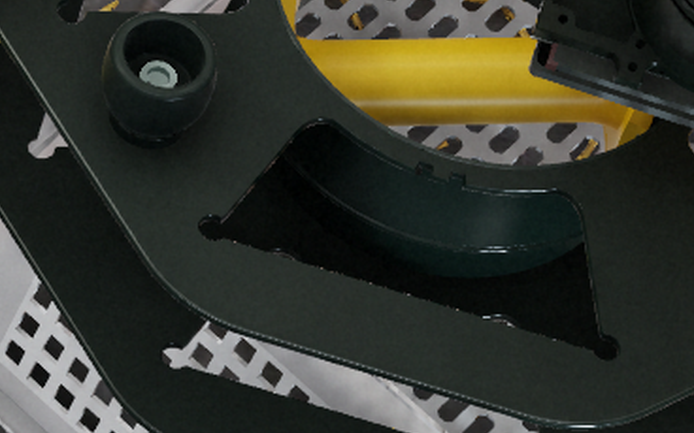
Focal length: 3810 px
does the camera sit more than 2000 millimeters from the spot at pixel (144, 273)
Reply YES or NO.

NO

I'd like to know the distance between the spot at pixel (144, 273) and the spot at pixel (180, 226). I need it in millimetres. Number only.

69

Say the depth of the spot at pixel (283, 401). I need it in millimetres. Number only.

1007

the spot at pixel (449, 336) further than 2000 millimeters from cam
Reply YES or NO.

NO

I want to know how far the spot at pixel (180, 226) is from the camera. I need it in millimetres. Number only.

954

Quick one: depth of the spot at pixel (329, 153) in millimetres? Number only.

1002

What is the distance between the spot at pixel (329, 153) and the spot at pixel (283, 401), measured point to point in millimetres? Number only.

67

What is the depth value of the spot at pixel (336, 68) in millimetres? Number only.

1036

